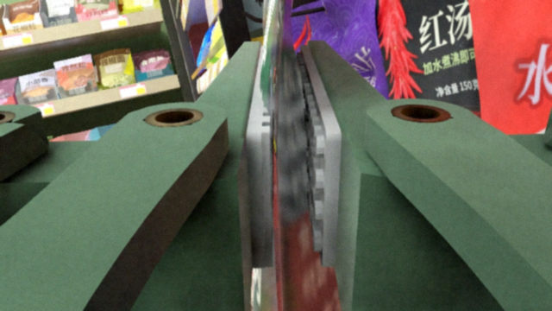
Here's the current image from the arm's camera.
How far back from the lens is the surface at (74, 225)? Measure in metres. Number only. 0.027
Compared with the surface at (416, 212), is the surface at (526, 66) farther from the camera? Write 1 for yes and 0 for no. 1
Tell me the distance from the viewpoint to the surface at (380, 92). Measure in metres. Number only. 0.433
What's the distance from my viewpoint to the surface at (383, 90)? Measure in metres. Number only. 0.431
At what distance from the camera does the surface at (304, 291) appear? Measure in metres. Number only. 0.078
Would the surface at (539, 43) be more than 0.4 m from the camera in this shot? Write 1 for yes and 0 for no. 0
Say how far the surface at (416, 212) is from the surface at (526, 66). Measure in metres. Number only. 0.212
